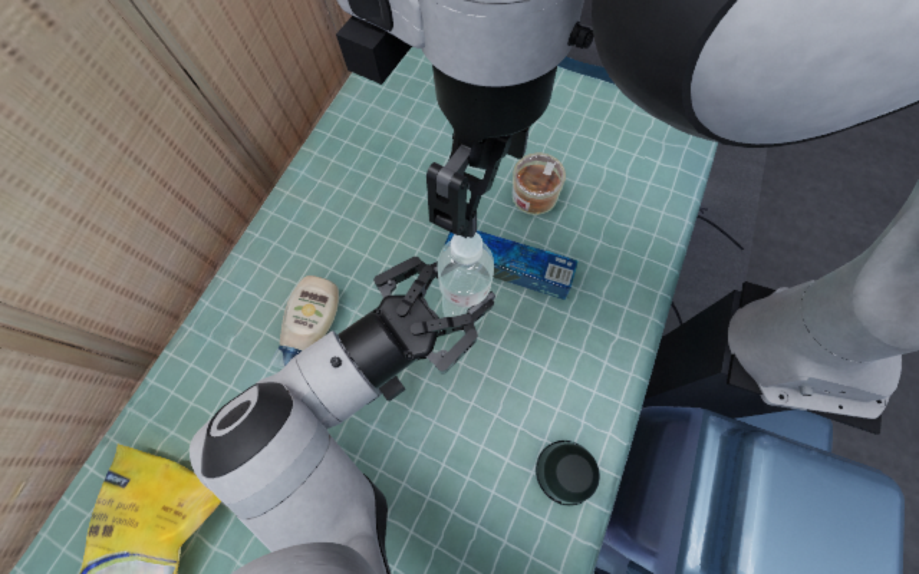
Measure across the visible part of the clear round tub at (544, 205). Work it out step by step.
True size ≈ 7.1 cm
Edge pixels: (512, 198), (554, 205)
Size in the image = √((554 - 512)² + (205 - 198)²) = 43 px
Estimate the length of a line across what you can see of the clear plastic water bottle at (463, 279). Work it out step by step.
True size ≈ 5.6 cm
Edge pixels: (438, 279), (492, 279)
Size in the image = 492 - 438 = 54 px
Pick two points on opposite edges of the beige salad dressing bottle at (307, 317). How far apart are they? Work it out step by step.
True size ≈ 11.3 cm
Edge pixels: (298, 348), (321, 278)
Size in the image = √((321 - 298)² + (348 - 278)²) = 74 px
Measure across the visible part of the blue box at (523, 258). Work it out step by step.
True size ≈ 6.4 cm
Edge pixels: (516, 284), (528, 245)
Size in the image = √((528 - 516)² + (284 - 245)²) = 41 px
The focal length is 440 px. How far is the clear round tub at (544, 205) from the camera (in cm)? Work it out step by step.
Depth = focal length × true size / size in the image = 440 × 7.1 / 43 = 72.7 cm
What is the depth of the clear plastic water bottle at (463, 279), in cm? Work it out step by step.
Depth = focal length × true size / size in the image = 440 × 5.6 / 54 = 45.6 cm
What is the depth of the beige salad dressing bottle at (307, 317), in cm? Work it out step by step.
Depth = focal length × true size / size in the image = 440 × 11.3 / 74 = 67.2 cm
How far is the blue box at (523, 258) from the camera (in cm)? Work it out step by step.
Depth = focal length × true size / size in the image = 440 × 6.4 / 41 = 68.7 cm
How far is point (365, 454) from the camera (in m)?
0.640
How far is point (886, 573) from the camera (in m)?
0.556
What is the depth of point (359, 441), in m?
0.646
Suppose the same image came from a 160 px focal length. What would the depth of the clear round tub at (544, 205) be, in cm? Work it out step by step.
Depth = focal length × true size / size in the image = 160 × 7.1 / 43 = 26.4 cm
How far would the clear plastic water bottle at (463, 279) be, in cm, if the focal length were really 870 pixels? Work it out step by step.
Depth = focal length × true size / size in the image = 870 × 5.6 / 54 = 90.2 cm
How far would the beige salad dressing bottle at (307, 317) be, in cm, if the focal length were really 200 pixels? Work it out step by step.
Depth = focal length × true size / size in the image = 200 × 11.3 / 74 = 30.5 cm
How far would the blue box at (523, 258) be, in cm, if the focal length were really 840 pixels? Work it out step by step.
Depth = focal length × true size / size in the image = 840 × 6.4 / 41 = 131.1 cm
